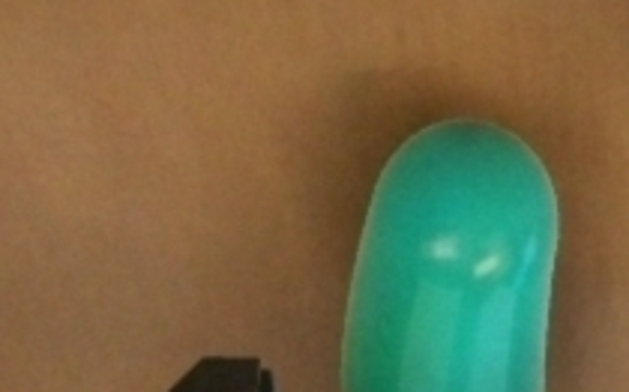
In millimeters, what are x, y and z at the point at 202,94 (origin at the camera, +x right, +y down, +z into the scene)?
(-12, -11, 150)

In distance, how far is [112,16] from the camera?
14.6 centimetres

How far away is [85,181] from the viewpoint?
158 millimetres

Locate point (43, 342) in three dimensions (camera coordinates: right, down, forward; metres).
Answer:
(-0.034, 0.019, 0.172)

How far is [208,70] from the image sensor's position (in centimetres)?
14.8

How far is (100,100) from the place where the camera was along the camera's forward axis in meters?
0.15

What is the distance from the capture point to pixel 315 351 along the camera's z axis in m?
0.17

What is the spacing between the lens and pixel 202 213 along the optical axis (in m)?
0.16

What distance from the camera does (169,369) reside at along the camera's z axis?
0.570 ft

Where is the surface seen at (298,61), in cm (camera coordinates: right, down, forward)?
(-0.2, -1.5, 14.7)

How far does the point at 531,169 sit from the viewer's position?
13.4cm

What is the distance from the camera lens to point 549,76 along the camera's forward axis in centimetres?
14.6
